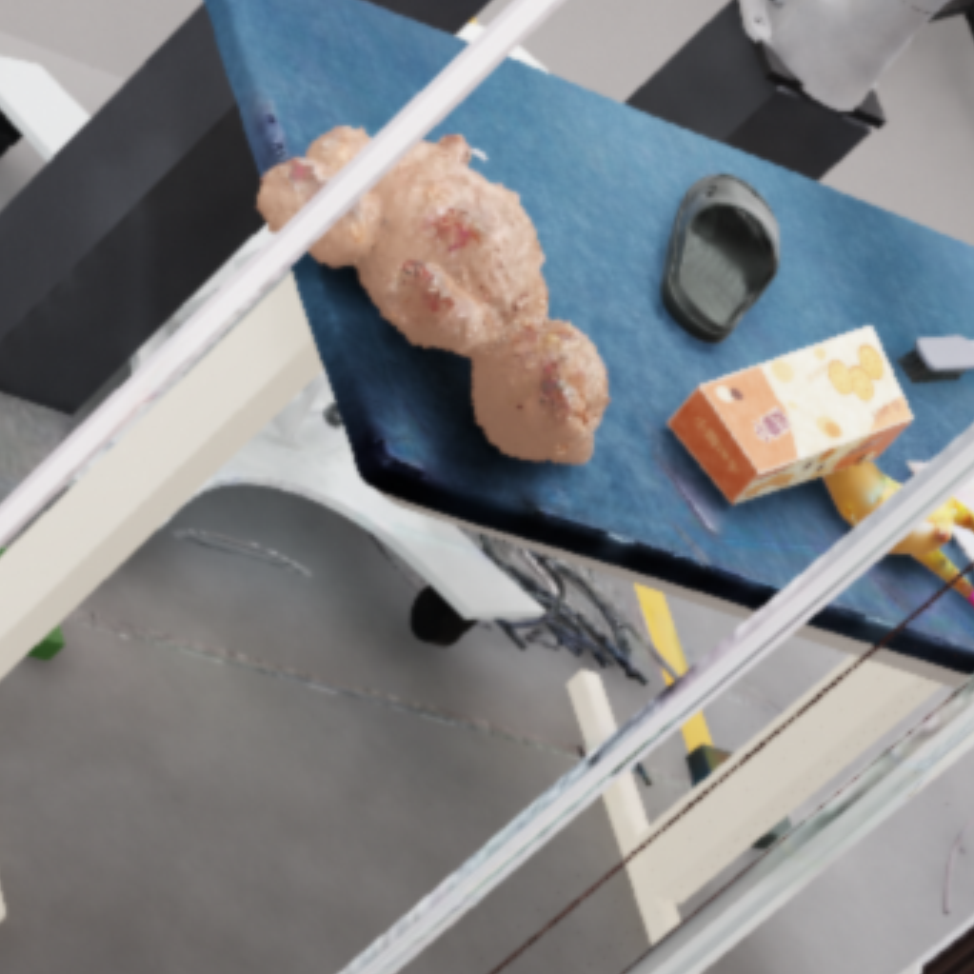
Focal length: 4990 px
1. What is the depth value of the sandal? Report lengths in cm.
471
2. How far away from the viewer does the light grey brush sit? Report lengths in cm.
484
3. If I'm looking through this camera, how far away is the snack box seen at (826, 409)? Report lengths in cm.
449
